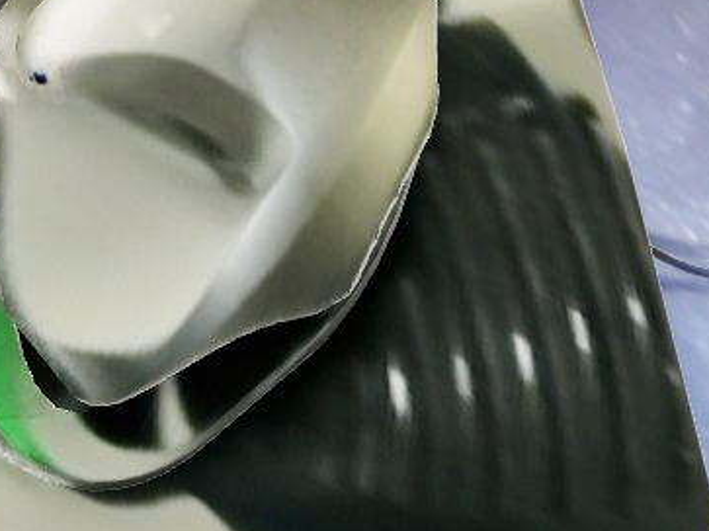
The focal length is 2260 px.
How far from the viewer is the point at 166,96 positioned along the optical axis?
39.7 cm

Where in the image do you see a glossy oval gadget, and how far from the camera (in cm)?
[166,200], 38.6 cm

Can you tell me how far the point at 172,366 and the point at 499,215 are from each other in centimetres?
8.2

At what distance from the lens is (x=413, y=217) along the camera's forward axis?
43.0 cm

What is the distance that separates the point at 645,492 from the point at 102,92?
0.120 metres

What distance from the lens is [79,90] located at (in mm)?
394

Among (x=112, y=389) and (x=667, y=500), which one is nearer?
(x=112, y=389)

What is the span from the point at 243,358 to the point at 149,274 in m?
0.033

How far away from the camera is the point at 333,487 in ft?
1.322

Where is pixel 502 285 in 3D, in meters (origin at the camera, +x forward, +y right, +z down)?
(0.423, 0.028, 0.004)

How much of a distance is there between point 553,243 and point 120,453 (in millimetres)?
92

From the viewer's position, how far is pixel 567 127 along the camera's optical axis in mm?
440

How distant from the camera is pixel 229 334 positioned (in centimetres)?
38.7

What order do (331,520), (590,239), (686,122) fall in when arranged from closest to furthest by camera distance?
(331,520)
(590,239)
(686,122)

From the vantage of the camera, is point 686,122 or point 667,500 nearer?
point 667,500

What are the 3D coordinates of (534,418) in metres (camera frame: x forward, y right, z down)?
(0.410, 0.033, 0.028)

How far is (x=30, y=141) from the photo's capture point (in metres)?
0.393

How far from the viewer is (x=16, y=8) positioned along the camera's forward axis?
40.8 cm
